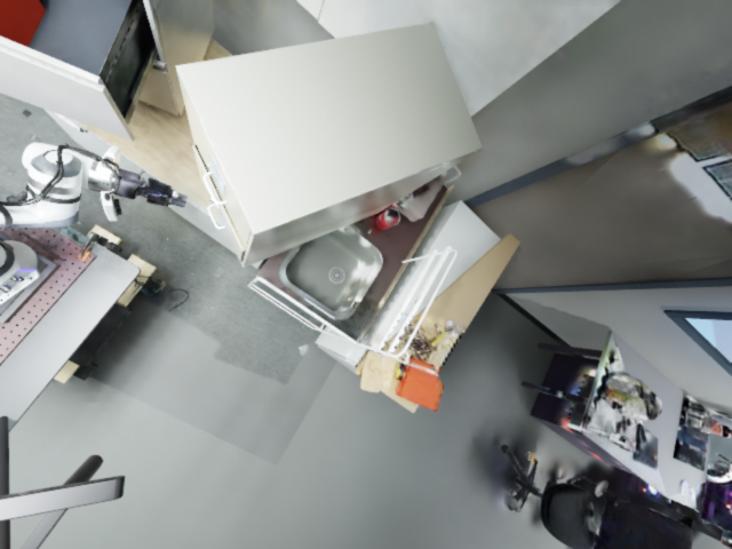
Checking: how far is the surface at x=22, y=50 from my camera right now? 0.71 m
Using depth, how far is the surface at x=135, y=318 from the orange case at x=427, y=383? 1.75 m
From this vantage point, how far off is the orange case at x=427, y=383? 1.70 m
What's the range from the camera to the beige filing cabinet at x=344, y=141? 0.83 m
